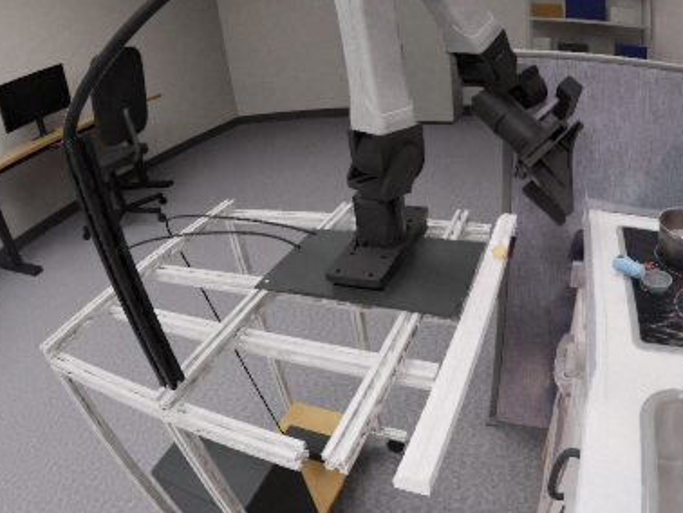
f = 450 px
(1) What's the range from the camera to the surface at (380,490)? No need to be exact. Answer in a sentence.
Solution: The range from the camera to the surface at (380,490) is 3 feet.
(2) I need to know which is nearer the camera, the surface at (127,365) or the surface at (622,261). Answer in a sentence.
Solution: Looking at the surface at (127,365) and the surface at (622,261), what sits nearer the lens is the surface at (622,261).
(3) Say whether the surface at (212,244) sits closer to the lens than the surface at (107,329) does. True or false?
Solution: False.
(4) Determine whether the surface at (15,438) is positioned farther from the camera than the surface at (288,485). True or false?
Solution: True.
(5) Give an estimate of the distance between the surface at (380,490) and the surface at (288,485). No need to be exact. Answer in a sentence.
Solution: The distance of the surface at (380,490) from the surface at (288,485) is about 1 foot.
